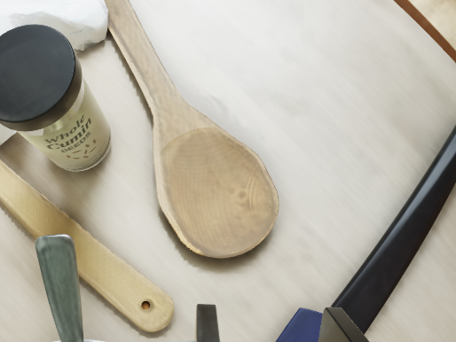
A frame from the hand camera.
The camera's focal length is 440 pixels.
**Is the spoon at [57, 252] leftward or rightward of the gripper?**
Left

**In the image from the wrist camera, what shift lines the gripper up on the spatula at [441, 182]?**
Right by 146 millimeters / up by 42 millimeters

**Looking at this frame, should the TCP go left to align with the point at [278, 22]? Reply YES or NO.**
NO

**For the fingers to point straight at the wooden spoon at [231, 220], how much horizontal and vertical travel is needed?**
Left by 4 millimeters / up by 17 millimeters

